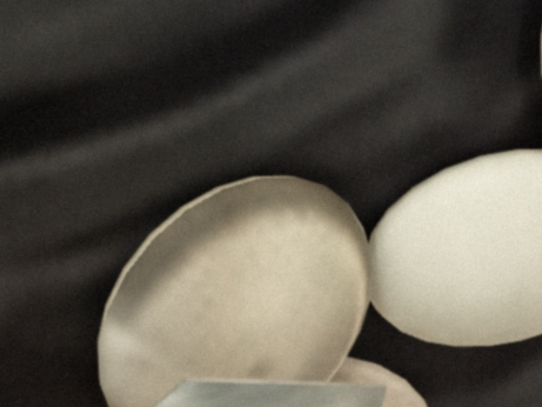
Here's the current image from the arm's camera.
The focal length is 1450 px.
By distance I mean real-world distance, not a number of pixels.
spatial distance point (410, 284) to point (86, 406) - 5 cm
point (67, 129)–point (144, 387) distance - 4 cm
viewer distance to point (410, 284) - 23 cm
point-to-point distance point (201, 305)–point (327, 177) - 3 cm
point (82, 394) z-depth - 23 cm
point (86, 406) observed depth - 23 cm
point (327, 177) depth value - 22 cm
